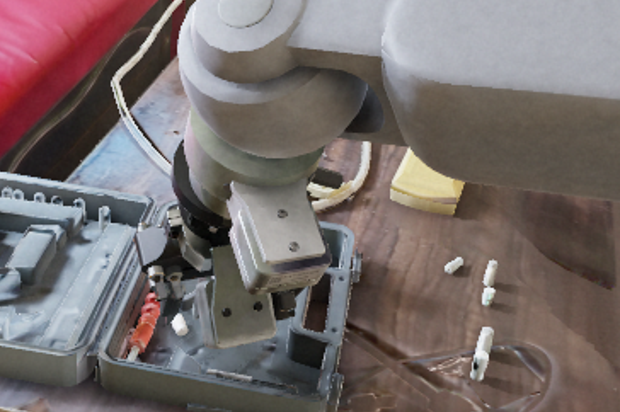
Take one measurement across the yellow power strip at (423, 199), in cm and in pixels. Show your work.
Real size ~ 6.2 cm
Opposite edges: (390, 191), (455, 207)
Apparent size = sqrt((455 - 390)**2 + (207 - 191)**2) = 67 px
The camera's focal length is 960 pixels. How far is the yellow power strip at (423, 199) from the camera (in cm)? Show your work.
Distance = focal length * real size / apparent size = 960 * 6.2 / 67 = 88.8 cm
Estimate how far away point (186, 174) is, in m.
0.552
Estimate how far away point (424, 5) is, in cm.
40.8
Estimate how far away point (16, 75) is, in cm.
119.2
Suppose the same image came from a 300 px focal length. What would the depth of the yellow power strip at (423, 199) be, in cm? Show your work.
Distance = focal length * real size / apparent size = 300 * 6.2 / 67 = 27.8 cm
